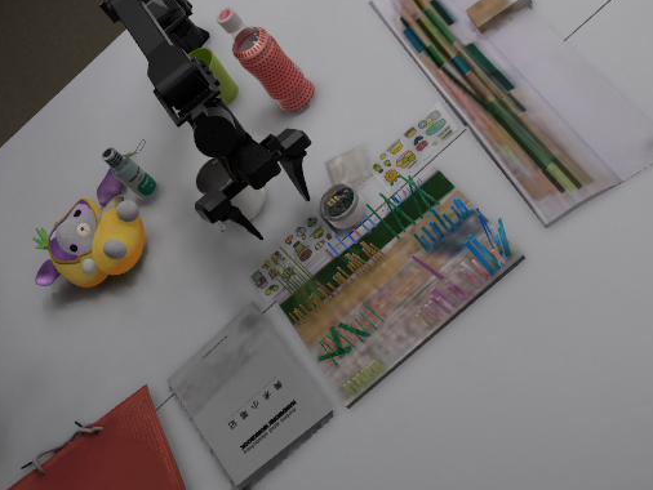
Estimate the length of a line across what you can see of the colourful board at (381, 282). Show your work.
Real size ≈ 30.6 cm
Edges: (299, 337), (482, 215)
Size in the image = √((482 - 299)² + (337 - 215)²) = 220 px
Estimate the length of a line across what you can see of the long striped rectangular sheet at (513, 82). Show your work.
Real size ≈ 18.8 cm
Edges: (462, 123), (565, 42)
Size in the image = √((565 - 462)² + (123 - 42)²) = 131 px
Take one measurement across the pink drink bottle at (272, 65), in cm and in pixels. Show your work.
Real size ≈ 6.1 cm
Edges: (257, 79), (285, 54)
Size in the image = √((285 - 257)² + (79 - 54)²) = 38 px
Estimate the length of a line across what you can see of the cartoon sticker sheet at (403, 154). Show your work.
Real size ≈ 14.3 cm
Edges: (377, 179), (449, 114)
Size in the image = √((449 - 377)² + (179 - 114)²) = 97 px
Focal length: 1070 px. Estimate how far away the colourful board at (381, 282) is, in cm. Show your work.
Distance from the camera = focal length · real size / size in the image = 1070 · 30.6 / 220 = 148.8 cm
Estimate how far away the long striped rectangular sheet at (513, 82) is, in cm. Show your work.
Distance from the camera = focal length · real size / size in the image = 1070 · 18.8 / 131 = 153.6 cm
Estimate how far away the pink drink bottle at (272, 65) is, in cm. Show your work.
Distance from the camera = focal length · real size / size in the image = 1070 · 6.1 / 38 = 171.8 cm
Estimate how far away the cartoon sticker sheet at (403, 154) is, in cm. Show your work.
Distance from the camera = focal length · real size / size in the image = 1070 · 14.3 / 97 = 157.7 cm
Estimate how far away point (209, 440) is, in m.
1.491
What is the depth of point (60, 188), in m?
1.997
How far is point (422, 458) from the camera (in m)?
1.324
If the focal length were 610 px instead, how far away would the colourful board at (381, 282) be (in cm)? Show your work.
Distance from the camera = focal length · real size / size in the image = 610 · 30.6 / 220 = 84.8 cm
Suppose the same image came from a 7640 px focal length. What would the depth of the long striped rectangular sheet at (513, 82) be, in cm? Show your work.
Distance from the camera = focal length · real size / size in the image = 7640 · 18.8 / 131 = 1096.4 cm
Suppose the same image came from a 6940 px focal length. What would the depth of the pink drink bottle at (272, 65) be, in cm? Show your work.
Distance from the camera = focal length · real size / size in the image = 6940 · 6.1 / 38 = 1114.1 cm
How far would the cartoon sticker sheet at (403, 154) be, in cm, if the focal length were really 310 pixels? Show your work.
Distance from the camera = focal length · real size / size in the image = 310 · 14.3 / 97 = 45.7 cm
